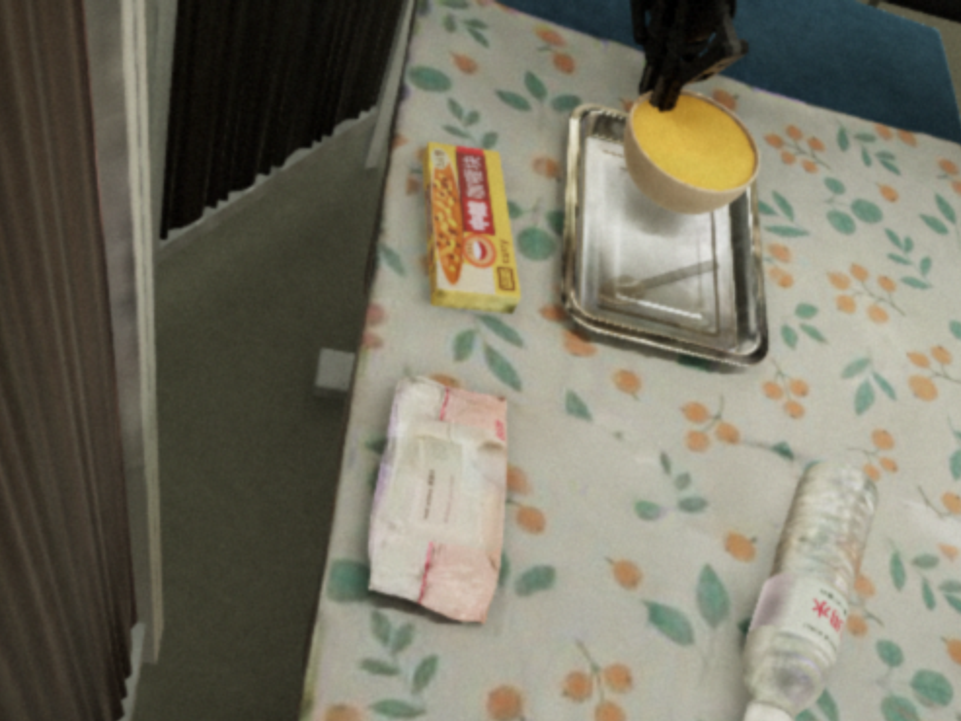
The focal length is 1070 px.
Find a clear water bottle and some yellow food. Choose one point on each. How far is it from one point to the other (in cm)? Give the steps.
Clear water bottle: pixel (782, 669), depth ≈ 69.1 cm
Yellow food: pixel (700, 129), depth ≈ 90.6 cm
Difference in the image plane ≈ 41.5 cm
Depth difference = 90.6 - 69.1 = 21.5 cm
Straight-line distance = sqrt(difference in the image plane^2 + depth difference^2) = sqrt(41.5^2 + 21.5^2) = 46.7 cm
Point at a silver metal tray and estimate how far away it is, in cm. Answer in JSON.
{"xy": [603, 242], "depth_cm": 89.6}
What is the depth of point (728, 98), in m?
1.032
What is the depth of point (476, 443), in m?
0.744
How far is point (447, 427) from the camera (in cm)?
74.3
